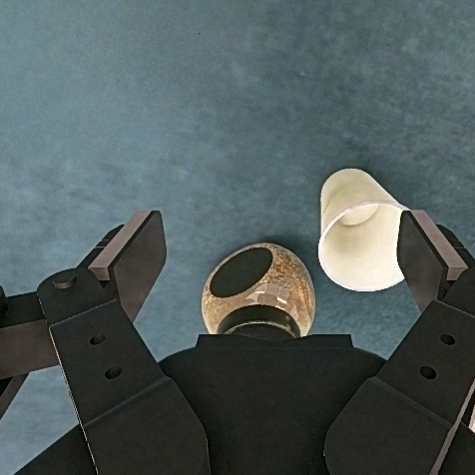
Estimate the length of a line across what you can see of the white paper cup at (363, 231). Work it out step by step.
Real size ≈ 9.3 cm
Opposite edges: (360, 291), (367, 173)
Size in pixels = √((367 - 360)² + (291 - 173)²) = 118 px
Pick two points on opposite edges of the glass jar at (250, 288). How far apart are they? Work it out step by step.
Real size ≈ 9.2 cm
Opposite edges: (203, 287), (314, 290)
Size in pixels = √((314 - 203)² + (290 - 287)²) = 111 px
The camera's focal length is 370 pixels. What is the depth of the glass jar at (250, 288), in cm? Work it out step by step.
Depth = focal length × real size / size in pixels = 370 × 9.2 / 111 = 30.7 cm
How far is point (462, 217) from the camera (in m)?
0.344
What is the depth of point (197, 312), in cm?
37.5
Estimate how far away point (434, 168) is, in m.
0.323
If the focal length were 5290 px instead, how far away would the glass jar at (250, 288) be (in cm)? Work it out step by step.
Depth = focal length × real size / size in pixels = 5290 × 9.2 / 111 = 438.5 cm
